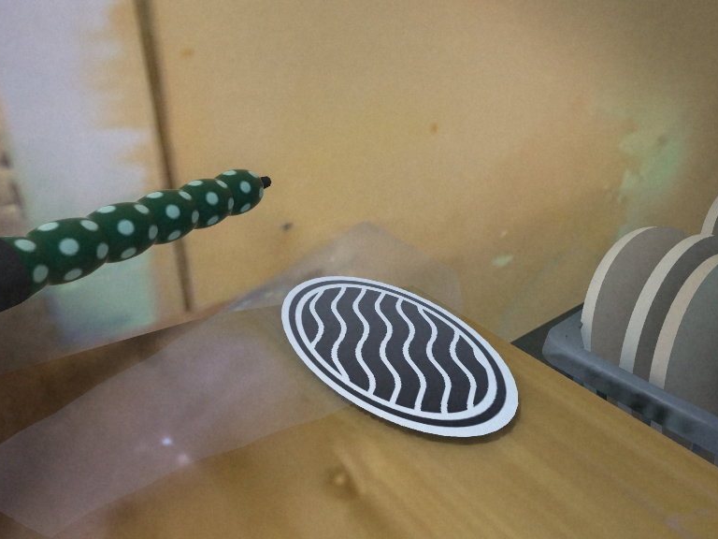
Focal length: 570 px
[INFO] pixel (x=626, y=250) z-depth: 495 millimeters.
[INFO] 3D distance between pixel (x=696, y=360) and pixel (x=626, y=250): 109 millimeters.
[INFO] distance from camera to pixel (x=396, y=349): 198 millimeters.
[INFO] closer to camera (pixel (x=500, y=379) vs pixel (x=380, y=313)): Pixel (x=500, y=379).
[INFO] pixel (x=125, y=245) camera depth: 184 millimeters.
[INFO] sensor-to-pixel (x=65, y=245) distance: 165 millimeters.
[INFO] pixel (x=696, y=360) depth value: 434 millimeters.
